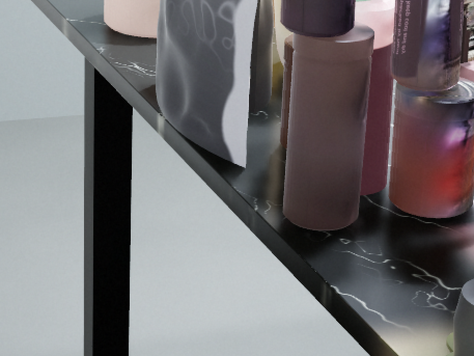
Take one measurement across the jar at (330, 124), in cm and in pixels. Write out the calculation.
True span ~ 6.1 cm
Edge pixels: (288, 122), (365, 127)
Span in pixels = sqrt((365 - 288)**2 + (127 - 122)**2) = 77 px
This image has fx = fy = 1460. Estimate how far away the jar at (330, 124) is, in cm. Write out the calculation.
Distance from the camera = focal length * true span / span in pixels = 1460 * 6.1 / 77 = 115.7 cm
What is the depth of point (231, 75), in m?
1.257
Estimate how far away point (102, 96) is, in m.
1.840
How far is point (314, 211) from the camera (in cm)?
115.1
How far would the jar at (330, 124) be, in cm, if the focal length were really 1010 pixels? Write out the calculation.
Distance from the camera = focal length * true span / span in pixels = 1010 * 6.1 / 77 = 80.0 cm
